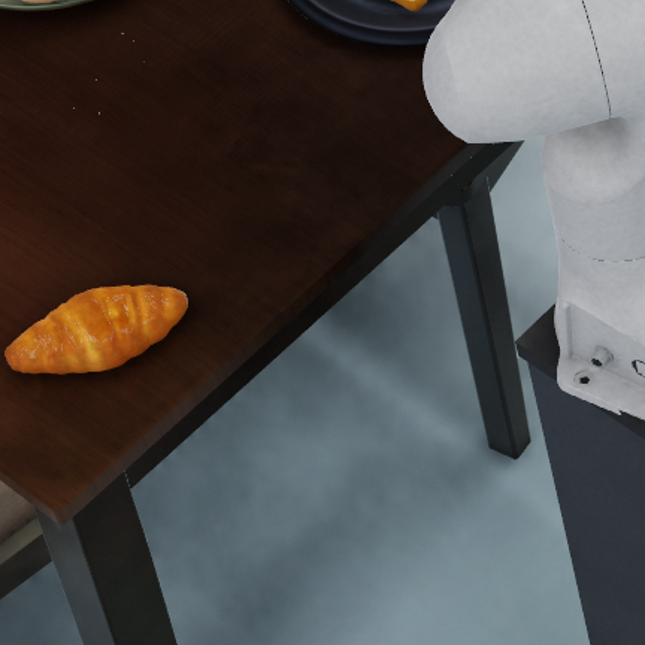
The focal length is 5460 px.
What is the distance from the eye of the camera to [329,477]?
5276 millimetres

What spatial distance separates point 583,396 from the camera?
14.174 ft

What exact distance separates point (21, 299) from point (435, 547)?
0.830 m

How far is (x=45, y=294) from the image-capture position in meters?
4.492

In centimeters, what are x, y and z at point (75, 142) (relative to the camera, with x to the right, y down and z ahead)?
(-20.8, -15.1, 458.6)

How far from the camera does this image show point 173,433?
4470 mm

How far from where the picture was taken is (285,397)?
534.3 cm

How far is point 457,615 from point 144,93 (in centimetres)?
77.3

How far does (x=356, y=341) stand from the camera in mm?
5371

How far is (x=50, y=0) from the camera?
4655 millimetres

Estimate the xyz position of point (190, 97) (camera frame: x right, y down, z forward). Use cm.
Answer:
(-11.1, -18.9, 459.6)

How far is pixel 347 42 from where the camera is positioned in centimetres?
460.5

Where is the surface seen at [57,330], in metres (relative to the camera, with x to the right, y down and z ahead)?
(-0.215, 0.007, 4.417)

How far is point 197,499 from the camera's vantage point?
5.285 m
